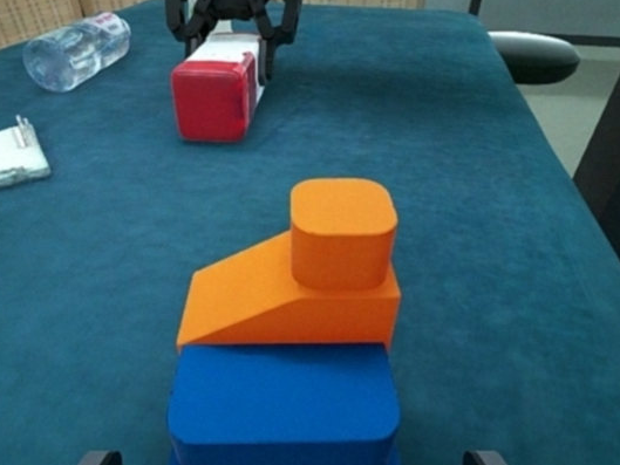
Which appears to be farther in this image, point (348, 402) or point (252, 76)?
point (252, 76)

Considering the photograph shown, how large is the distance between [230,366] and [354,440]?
0.127 ft

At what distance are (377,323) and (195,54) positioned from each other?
0.327m

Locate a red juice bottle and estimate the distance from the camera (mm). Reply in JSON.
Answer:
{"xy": [231, 77], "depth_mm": 331}

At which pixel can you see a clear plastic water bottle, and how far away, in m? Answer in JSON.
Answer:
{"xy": [109, 39], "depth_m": 0.509}

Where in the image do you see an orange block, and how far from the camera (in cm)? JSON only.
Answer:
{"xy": [252, 292], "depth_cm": 12.4}

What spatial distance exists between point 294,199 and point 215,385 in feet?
0.179

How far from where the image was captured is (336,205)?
114 millimetres

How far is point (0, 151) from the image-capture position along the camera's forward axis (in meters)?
0.328

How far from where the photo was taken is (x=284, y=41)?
0.419 metres

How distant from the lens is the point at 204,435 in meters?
0.101

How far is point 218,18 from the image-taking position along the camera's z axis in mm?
434

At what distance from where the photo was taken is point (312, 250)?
108 mm

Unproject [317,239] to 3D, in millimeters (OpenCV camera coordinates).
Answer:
(2, 2, 105)

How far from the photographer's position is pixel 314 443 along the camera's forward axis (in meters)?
0.102

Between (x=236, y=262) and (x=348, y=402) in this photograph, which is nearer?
(x=348, y=402)

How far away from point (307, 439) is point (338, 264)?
43 millimetres

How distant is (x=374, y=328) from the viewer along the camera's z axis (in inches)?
4.81

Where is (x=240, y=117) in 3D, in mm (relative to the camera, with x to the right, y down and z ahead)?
(-57, -95, 350)

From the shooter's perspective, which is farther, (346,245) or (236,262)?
(236,262)
